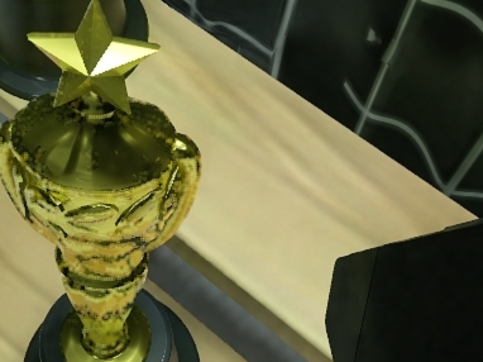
In the photo, the spot at [462, 218] is found to the right of the gripper.
In the gripper's forward direction, the gap from the tips to the gold trophy at [106, 346] measures 2.1 inches.
Measured along the approach axis, the fingertips are short of the spot at [462, 218] by 3.2 inches.
The axial distance from the jaws to the spot at [336, 144] is 3.9 inches.
Relative to the end effector, the spot at [336, 144] falls on the right.
